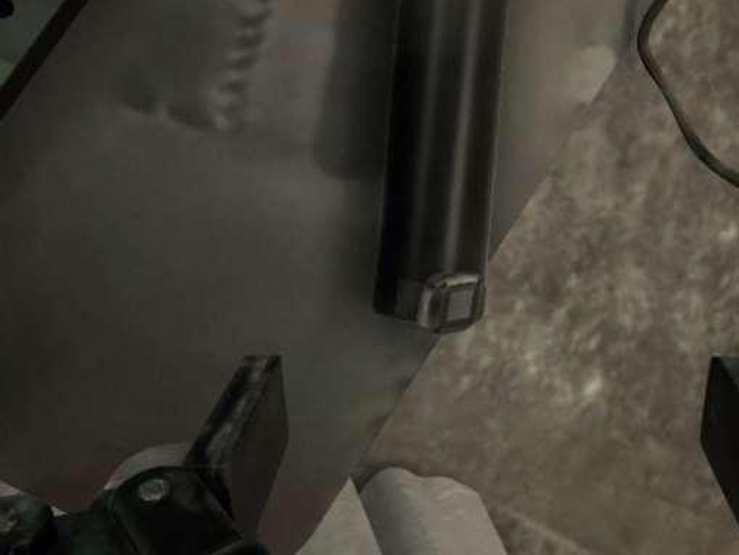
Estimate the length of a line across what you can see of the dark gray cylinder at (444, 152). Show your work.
Physical size: about 3.8 cm
Opposite edges: (384, 148), (496, 156)
Size in the image = sqrt((496 - 384)^2 + (156 - 148)^2) = 112 px
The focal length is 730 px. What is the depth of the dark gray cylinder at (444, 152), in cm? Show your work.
Distance = focal length * physical size / size in the image = 730 * 3.8 / 112 = 24.8 cm
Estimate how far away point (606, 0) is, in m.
0.292
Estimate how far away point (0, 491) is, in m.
0.585
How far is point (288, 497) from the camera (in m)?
0.271
